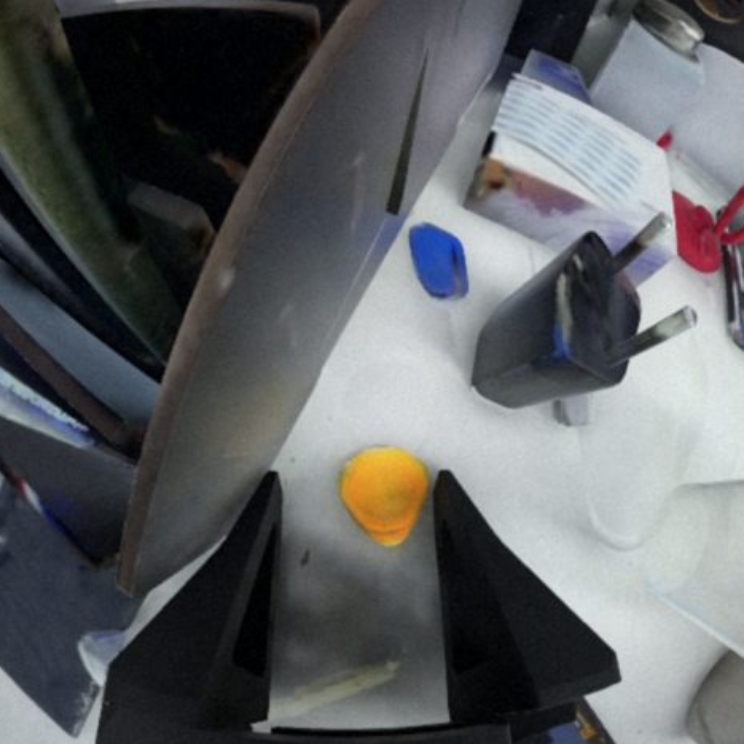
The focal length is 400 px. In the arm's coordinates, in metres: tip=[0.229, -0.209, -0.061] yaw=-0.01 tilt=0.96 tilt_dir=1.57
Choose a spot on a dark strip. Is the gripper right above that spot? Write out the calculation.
Dark strip: pixel (402, 176)
Going straight down, the gripper lands at: (358, 481)
Gap right in the picture ≈ 0.009 m
Gap up in the picture ≈ 0.066 m
Picture right, in the arm's axes = (cos(yaw), sin(yaw)) = (cos(-0.01), sin(-0.01)) = (1.000, -0.010)
Picture up, in the arm's axes = (-sin(yaw), cos(yaw)) = (0.010, 1.000)
Move = gap right · picture right + gap up · picture up = 0.009 · (1.000, -0.010) + 0.066 · (0.010, 1.000) = (0.010, 0.066) m
Target = tip + move = (0.229, -0.209) + (0.010, 0.066) = (0.239, -0.143) m
Distance to move = √(0.010² + 0.066²) = 0.067 m
Lined up (within 0.02 m)? 0.067 ≥ 0.02, so no
